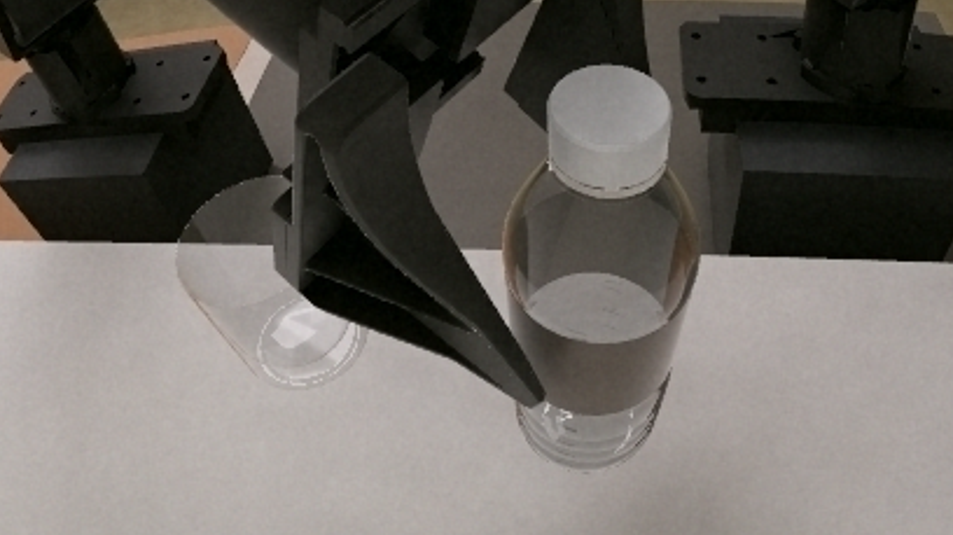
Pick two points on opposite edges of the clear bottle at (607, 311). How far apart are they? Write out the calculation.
True size ≈ 5.2 cm
Opposite edges: (507, 306), (683, 316)
Size in pixels = √((683 - 507)² + (316 - 306)²) = 176 px
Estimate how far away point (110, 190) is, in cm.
49.8
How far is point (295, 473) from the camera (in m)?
0.327
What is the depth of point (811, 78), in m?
0.365
